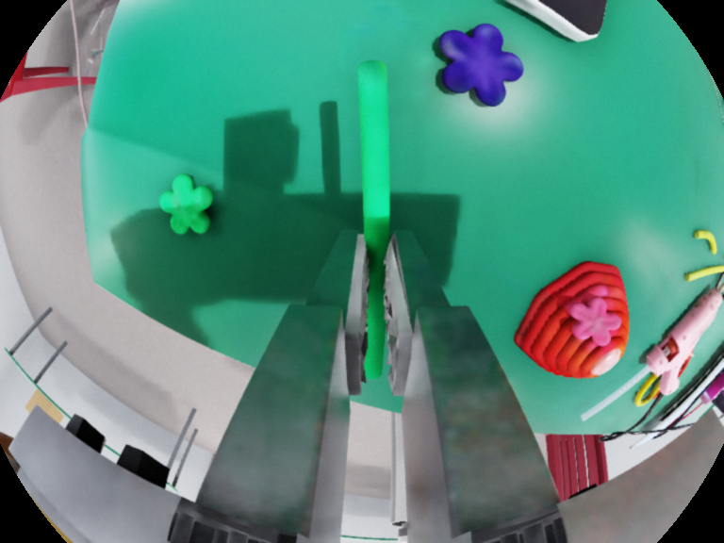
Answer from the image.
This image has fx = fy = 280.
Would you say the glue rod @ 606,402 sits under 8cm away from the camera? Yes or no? No
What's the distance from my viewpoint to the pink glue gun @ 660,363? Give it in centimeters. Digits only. 13.2
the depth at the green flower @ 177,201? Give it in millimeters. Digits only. 105
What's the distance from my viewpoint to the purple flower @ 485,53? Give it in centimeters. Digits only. 6.8
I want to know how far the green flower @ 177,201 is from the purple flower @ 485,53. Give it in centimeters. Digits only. 14.0
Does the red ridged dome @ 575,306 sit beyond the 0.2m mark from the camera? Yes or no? No
